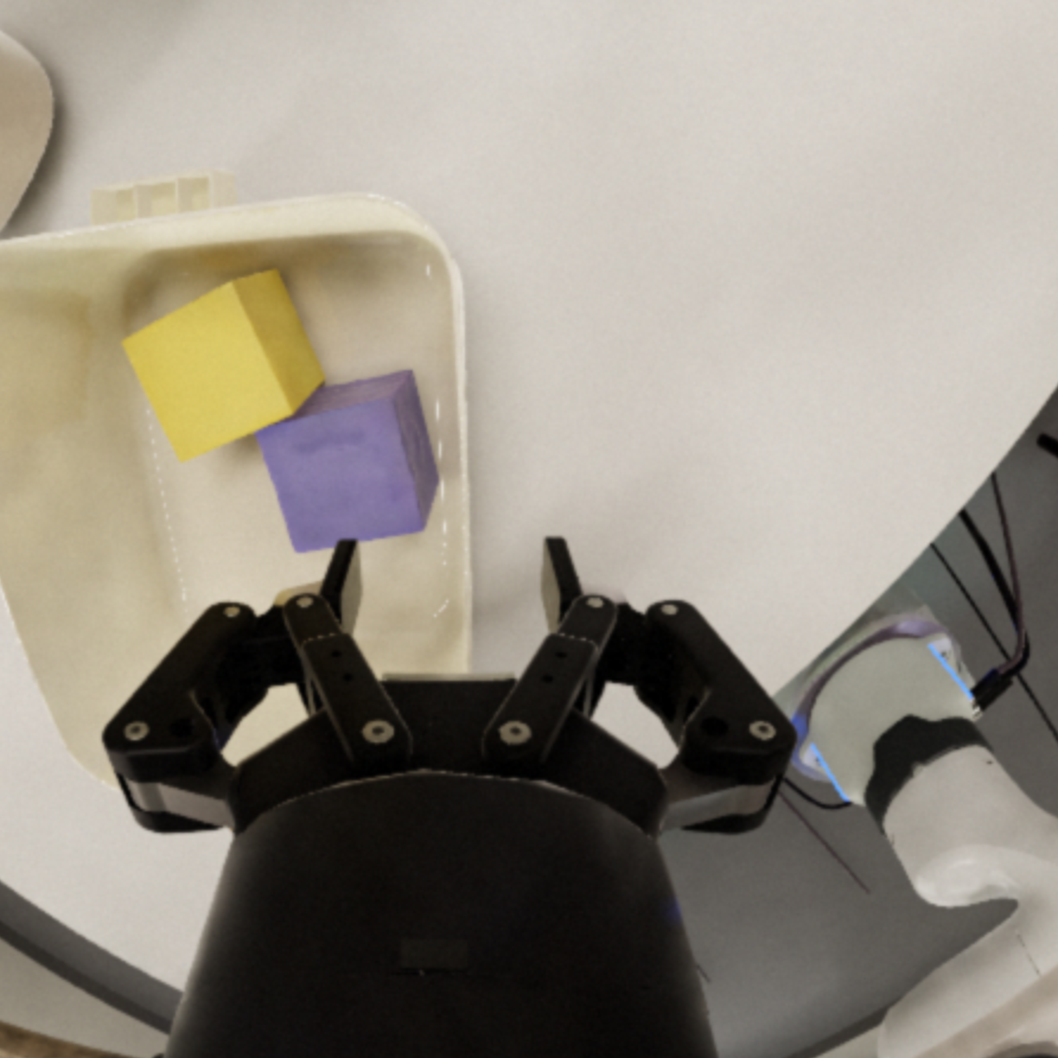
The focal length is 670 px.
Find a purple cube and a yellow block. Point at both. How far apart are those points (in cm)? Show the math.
Purple cube: pixel (371, 473), depth ≈ 27.4 cm
Yellow block: pixel (238, 385), depth ≈ 26.3 cm
Offset in the image plane ≈ 6.5 cm
Depth offset = 27.4 - 26.3 = 1.1 cm
Distance = √(offset in the image plane² + depth offset²) = √(6.5² + 1.1²) = 6.6 cm
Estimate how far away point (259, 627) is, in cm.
16.2
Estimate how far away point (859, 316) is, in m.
0.30
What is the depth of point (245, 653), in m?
0.16
